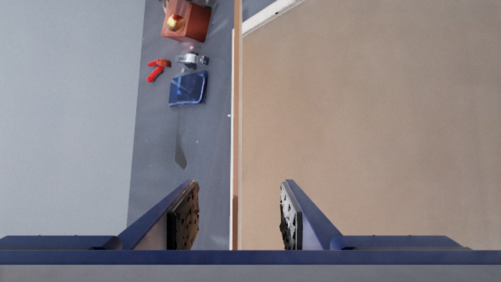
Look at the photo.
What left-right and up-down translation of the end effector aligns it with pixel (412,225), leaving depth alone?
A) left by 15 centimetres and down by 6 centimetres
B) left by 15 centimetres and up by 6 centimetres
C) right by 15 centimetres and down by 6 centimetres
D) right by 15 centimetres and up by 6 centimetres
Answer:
C
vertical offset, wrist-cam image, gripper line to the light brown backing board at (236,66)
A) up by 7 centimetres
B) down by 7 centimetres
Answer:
A
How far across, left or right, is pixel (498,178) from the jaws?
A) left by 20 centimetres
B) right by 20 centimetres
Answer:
B
